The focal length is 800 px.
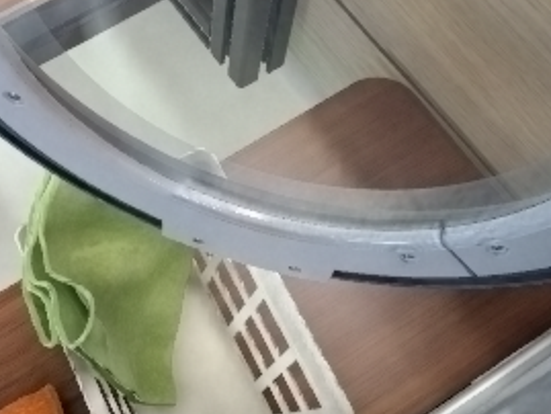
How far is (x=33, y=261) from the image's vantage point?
0.333 meters

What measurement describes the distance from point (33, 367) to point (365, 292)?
17.5 cm

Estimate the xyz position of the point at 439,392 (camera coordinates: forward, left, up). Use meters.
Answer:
(0.404, -0.080, -0.092)

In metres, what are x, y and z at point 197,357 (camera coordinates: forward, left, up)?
(0.395, 0.039, -0.075)

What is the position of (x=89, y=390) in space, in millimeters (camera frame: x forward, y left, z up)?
(328, 79, -78)

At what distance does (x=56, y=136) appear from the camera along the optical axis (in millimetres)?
271

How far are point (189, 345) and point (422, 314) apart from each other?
0.121 m

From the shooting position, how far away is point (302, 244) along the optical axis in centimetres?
29.6

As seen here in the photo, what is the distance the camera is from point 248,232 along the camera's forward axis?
29.8 cm

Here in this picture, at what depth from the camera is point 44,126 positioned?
0.875 feet

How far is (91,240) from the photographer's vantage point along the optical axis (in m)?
0.359

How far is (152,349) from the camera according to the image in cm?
38.7

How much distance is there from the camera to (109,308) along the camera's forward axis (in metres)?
0.357

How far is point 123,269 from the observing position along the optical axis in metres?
0.362
